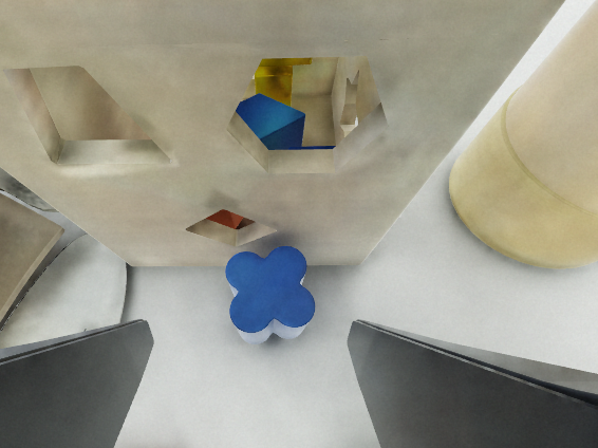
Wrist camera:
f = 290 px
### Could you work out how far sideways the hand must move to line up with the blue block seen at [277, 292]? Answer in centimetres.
right 1.1

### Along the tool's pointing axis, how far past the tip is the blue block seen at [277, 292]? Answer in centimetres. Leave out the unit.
2.7

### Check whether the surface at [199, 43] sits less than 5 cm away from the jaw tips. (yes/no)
No.

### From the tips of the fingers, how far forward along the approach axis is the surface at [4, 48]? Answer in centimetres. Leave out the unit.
0.8

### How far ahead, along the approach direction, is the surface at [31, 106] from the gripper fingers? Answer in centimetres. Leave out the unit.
1.9

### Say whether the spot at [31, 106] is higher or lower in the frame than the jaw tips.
Higher.

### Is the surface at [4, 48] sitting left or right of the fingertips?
left

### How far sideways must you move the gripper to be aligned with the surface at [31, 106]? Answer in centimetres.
left 5.5

